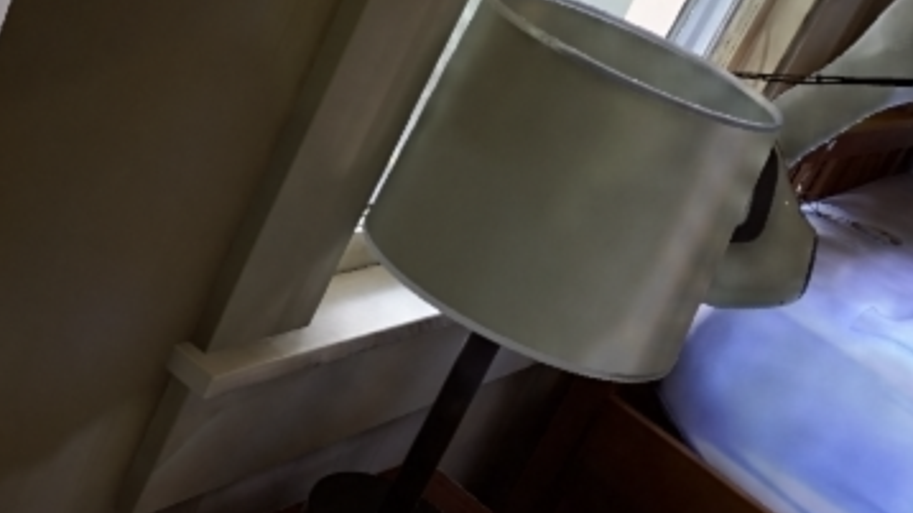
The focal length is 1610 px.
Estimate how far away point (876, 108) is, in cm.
153.3
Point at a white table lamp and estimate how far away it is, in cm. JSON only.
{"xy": [521, 233], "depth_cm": 117.7}
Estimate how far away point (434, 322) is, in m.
1.501
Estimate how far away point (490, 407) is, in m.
1.920
